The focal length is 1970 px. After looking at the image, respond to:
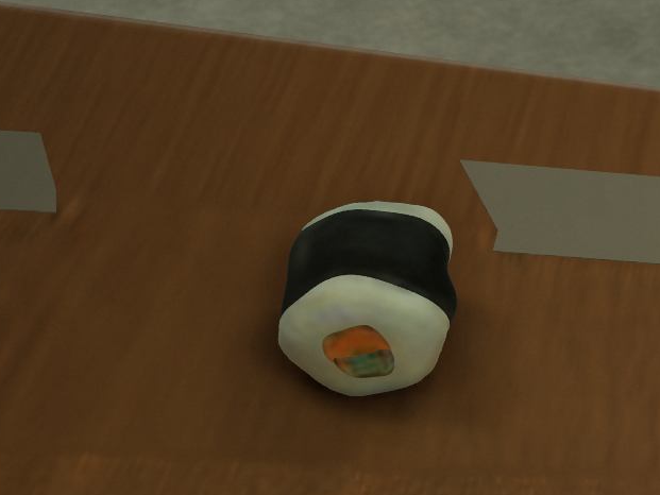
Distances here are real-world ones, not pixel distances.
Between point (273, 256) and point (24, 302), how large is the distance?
0.06 metres

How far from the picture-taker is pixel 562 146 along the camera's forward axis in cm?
48.6

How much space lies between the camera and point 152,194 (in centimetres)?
47.8

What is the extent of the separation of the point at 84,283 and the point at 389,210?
0.253 ft

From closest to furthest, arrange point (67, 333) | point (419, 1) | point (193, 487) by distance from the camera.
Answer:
point (193, 487) → point (67, 333) → point (419, 1)

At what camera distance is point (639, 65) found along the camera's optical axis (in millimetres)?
1578

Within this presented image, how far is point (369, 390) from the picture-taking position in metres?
0.42

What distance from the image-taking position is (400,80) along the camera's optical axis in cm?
50.6

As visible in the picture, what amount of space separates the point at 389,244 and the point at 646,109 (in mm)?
106

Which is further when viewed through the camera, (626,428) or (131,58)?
(131,58)

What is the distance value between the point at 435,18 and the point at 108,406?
1.23 m

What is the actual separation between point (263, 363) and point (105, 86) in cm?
10.7

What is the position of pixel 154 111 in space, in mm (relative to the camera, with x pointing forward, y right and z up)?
(500, -44, 35)

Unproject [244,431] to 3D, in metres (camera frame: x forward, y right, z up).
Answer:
(0.423, -0.018, -0.039)

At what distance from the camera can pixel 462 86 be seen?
50.3 centimetres

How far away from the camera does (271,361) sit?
437 mm

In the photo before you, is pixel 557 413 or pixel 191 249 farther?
pixel 191 249

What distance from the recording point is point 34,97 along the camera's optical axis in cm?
50.6

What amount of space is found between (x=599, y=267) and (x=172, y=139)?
0.11 meters

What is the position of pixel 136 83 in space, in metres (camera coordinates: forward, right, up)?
(0.508, -0.050, 0.042)

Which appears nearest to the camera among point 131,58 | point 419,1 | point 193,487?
point 193,487

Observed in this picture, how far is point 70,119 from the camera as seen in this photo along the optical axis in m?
0.50

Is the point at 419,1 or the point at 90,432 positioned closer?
the point at 90,432
